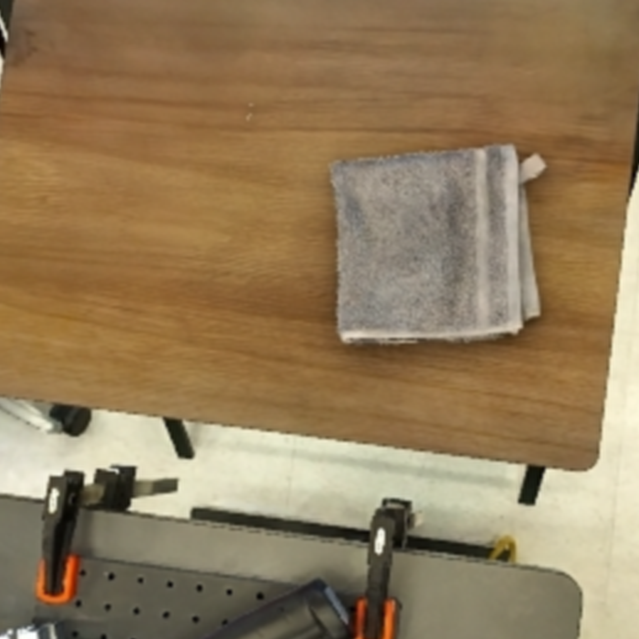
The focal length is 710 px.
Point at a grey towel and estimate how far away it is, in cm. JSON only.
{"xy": [400, 280], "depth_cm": 64.2}
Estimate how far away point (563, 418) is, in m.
0.643
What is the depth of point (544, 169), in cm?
63.6
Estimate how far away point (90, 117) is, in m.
0.709
